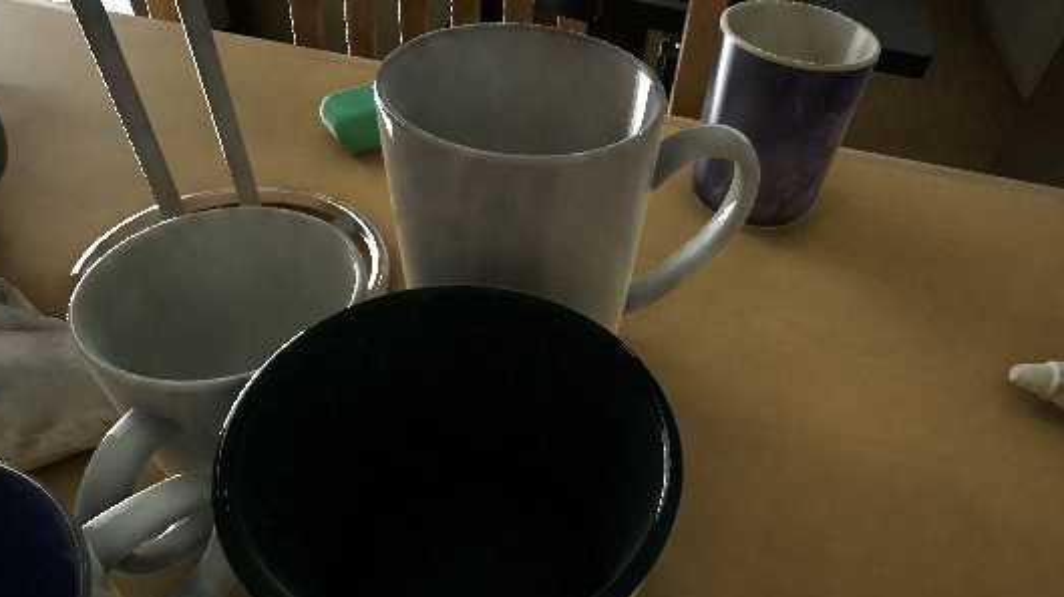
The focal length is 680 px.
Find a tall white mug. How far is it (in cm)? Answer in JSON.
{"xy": [544, 135], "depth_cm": 26.4}
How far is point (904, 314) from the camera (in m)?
0.340
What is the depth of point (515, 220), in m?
0.193
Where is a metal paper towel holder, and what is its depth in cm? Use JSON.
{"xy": [234, 147], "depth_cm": 26.8}
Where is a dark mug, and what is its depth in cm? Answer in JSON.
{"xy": [523, 461], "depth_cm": 23.4}
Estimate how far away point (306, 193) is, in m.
0.348
